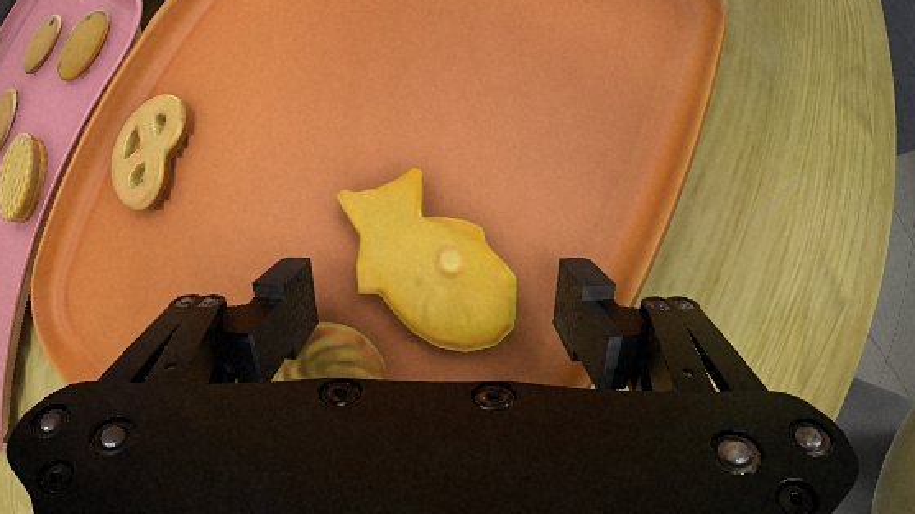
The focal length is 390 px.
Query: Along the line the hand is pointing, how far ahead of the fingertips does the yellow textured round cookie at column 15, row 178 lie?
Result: roughly 2.9 centimeters
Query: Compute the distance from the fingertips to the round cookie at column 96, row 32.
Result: roughly 21.6 centimeters
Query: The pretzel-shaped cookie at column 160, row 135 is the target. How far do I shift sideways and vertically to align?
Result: left: 10.5 centimeters, up: 4.3 centimeters
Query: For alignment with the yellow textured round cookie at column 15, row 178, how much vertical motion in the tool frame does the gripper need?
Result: up: 3.6 centimeters
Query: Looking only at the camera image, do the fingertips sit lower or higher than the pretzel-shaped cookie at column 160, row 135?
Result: lower
